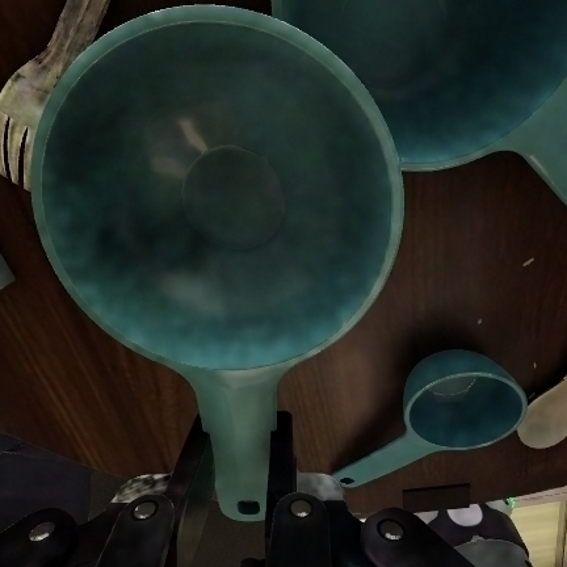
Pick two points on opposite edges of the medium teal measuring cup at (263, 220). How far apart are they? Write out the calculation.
Real size ≈ 8.2 cm
Opposite edges: (106, 331), (390, 132)
Size in the image = √((390 - 106)² + (331 - 132)²) = 347 px
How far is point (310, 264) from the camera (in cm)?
11.3
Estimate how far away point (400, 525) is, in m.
0.074
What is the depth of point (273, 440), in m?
0.106
